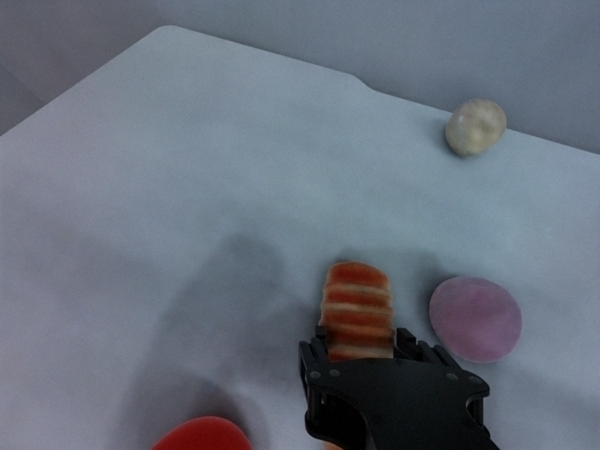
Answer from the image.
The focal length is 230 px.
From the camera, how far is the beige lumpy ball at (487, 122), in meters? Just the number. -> 0.264
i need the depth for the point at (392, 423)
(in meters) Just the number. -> 0.087
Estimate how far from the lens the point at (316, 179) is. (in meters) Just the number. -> 0.288
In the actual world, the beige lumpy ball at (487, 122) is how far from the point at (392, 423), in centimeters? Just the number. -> 32.1
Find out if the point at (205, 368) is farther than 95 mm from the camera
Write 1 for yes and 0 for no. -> 1
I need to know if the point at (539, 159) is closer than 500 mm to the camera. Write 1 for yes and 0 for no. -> 1
